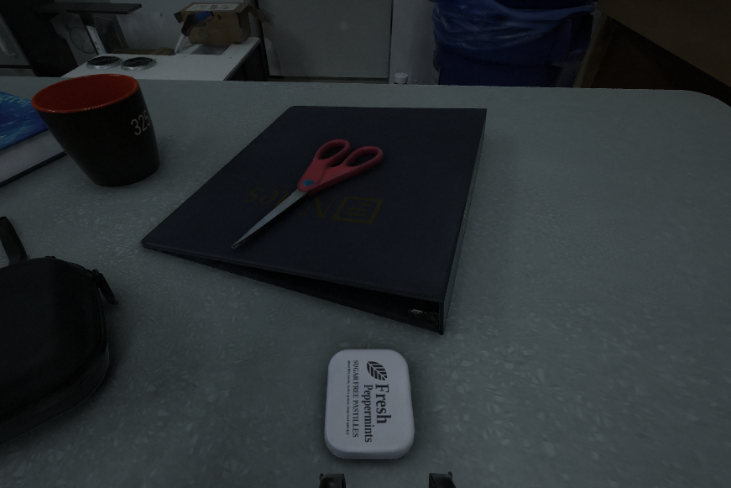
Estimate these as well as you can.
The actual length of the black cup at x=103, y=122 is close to 4.6 in.
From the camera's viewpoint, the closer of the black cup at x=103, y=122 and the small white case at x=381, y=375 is the small white case.
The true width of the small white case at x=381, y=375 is 1.9 in.
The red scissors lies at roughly 13.5 in from the camera.
